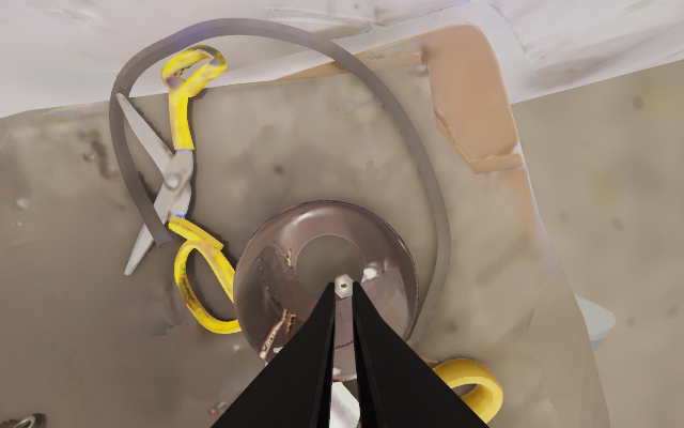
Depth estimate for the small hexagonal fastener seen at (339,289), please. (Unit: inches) Around 4.1 inches.
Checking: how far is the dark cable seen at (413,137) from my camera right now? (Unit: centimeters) I'd say 14.9 centimeters.
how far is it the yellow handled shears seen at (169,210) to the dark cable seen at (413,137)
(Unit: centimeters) About 18.2 centimeters apart.
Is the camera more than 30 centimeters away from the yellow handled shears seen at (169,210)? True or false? false
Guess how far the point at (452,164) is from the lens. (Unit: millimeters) Close to 158 millimeters.
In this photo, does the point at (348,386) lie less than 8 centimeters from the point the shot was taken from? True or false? false
